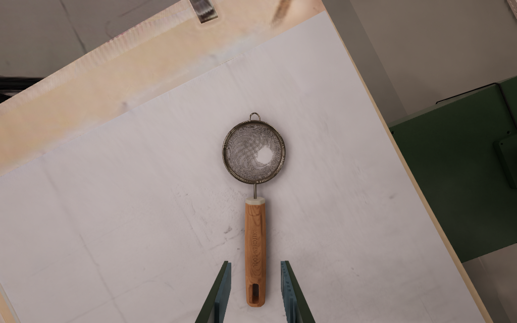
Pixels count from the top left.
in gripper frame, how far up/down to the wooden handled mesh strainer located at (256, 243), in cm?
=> 1.7 centimetres up
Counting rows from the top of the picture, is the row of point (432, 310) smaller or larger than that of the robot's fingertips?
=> larger
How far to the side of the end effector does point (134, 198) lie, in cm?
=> 14.6 centimetres to the left
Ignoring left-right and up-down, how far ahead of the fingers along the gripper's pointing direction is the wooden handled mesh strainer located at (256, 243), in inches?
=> 1.0 inches
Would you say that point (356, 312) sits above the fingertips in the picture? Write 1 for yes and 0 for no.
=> 0
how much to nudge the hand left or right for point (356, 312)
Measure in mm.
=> 115 millimetres to the right
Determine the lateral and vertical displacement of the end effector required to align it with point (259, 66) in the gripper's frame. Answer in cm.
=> 0.3 centimetres to the right and 21.4 centimetres up
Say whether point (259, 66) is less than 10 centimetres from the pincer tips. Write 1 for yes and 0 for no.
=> 0
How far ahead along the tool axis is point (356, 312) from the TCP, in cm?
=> 4.7 centimetres
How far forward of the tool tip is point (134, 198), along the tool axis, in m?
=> 0.045 metres
